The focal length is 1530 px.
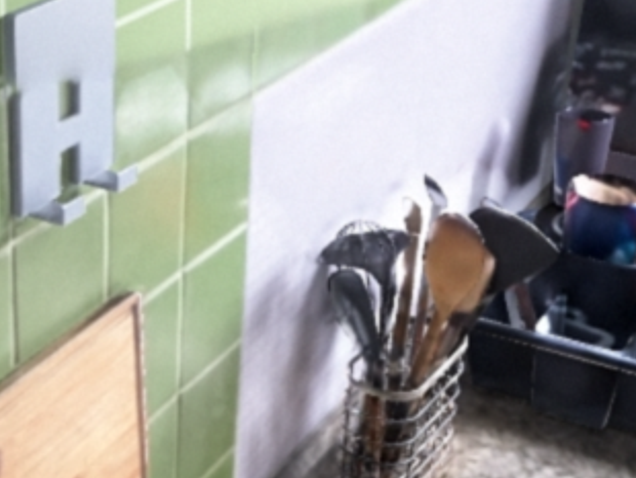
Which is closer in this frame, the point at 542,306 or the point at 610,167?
the point at 542,306

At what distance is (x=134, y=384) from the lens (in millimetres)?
1058

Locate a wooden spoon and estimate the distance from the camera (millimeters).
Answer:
(448, 282), 1312 millimeters

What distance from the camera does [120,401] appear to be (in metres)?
1.04

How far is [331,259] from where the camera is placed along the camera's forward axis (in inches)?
52.97

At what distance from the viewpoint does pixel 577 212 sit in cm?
168.1

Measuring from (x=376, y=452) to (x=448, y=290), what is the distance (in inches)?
6.98

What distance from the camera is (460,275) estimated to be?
131.1cm

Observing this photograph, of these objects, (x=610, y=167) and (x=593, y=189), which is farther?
(x=610, y=167)

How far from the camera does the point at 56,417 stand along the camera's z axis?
3.186 ft

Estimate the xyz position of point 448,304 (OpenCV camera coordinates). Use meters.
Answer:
(0.110, 0.056, 1.317)

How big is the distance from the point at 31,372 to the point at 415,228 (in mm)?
552

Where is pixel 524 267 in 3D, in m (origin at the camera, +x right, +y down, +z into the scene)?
(0.183, 0.026, 1.397)

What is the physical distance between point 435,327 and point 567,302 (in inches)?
15.21

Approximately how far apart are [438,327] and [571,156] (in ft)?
1.51

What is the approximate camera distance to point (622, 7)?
6.318 feet

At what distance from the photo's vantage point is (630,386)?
1570 mm
